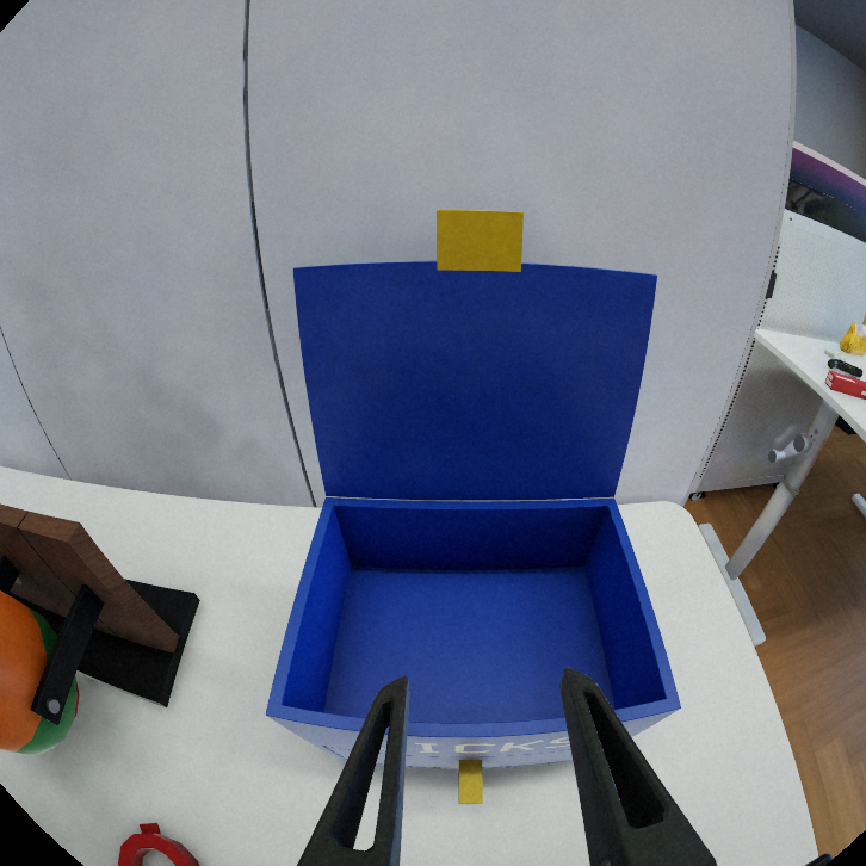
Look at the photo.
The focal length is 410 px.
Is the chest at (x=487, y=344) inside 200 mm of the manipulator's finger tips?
yes
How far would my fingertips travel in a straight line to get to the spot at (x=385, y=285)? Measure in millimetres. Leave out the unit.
155
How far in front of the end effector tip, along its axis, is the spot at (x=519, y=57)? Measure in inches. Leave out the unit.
6.2
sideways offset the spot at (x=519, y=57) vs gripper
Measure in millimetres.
right: 31
